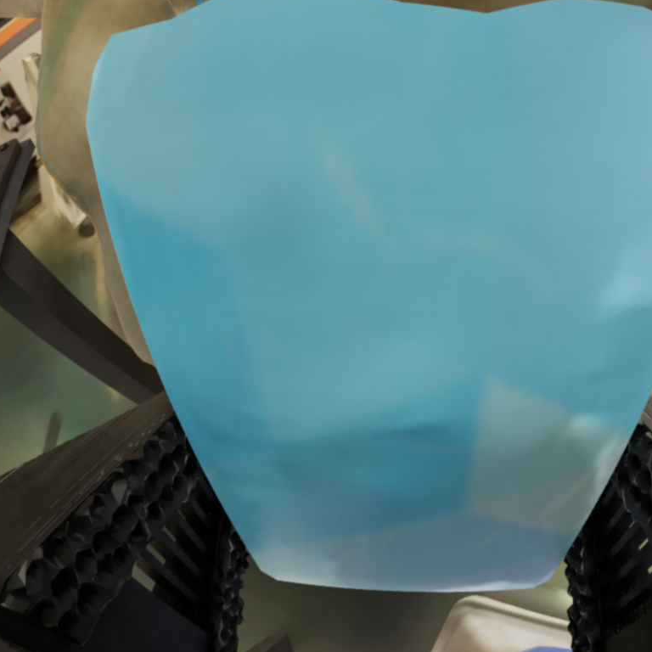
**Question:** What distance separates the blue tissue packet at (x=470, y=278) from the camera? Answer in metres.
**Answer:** 0.040

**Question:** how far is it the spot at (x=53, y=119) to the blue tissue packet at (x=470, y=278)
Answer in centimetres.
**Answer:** 49.4

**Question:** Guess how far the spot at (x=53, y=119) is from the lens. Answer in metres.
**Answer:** 0.379

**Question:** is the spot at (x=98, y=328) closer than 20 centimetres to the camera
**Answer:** no

